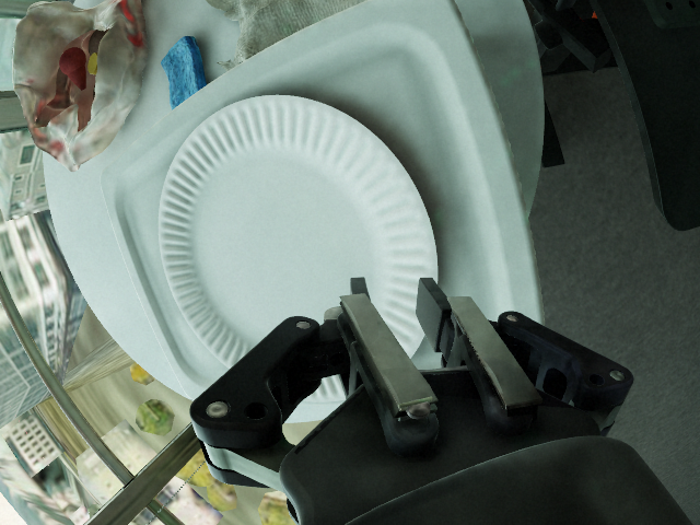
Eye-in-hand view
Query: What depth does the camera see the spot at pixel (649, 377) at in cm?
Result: ~94.9 centimetres
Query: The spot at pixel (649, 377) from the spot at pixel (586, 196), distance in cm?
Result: ~79.2 centimetres
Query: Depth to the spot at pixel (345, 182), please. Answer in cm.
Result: ~20.5 centimetres
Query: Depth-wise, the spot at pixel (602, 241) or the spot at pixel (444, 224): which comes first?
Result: The spot at pixel (444, 224)
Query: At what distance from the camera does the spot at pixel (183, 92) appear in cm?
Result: ~39.0 centimetres
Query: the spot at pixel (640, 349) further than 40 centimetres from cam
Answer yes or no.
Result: Yes
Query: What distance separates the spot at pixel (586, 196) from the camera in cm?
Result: ~89.2 centimetres
